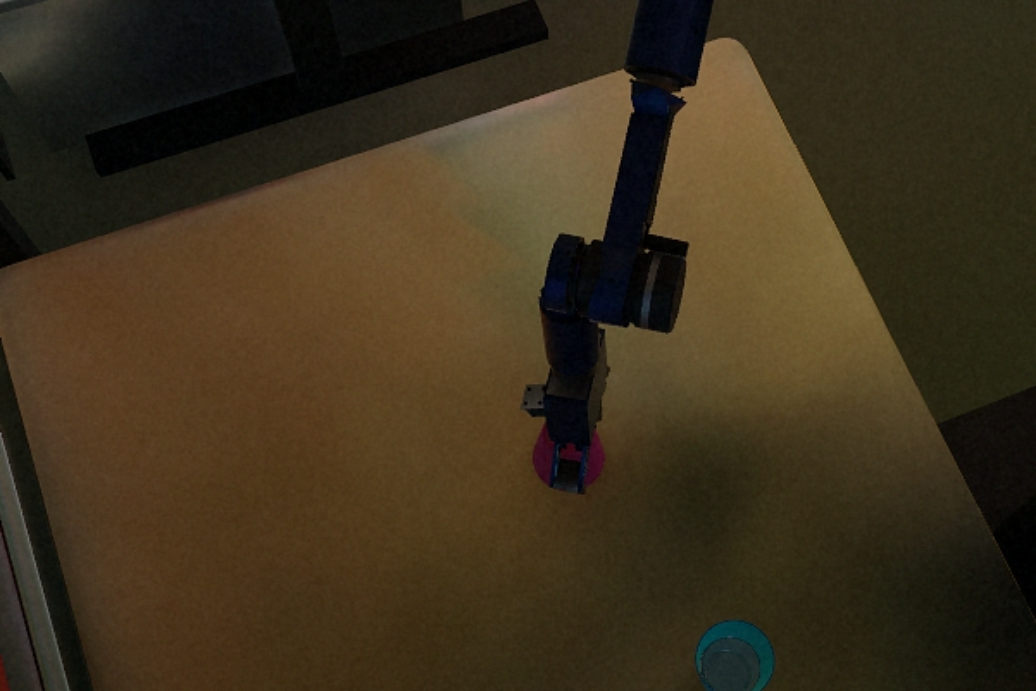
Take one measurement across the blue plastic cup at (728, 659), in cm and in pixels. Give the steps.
Actual size ≈ 7.9 cm
Opposite edges: (695, 659), (773, 659)
Size in pixels = 773 − 695 = 78 px
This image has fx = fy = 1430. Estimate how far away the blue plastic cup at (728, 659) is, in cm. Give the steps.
Distance from the camera = focal length × actual size ÷ size in pixels = 1430 × 7.9 ÷ 78 = 144.8 cm
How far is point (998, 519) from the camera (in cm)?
189.7
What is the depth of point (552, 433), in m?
1.31
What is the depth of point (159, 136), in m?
2.44
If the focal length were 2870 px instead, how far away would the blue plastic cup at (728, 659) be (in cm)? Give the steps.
Distance from the camera = focal length × actual size ÷ size in pixels = 2870 × 7.9 ÷ 78 = 290.7 cm
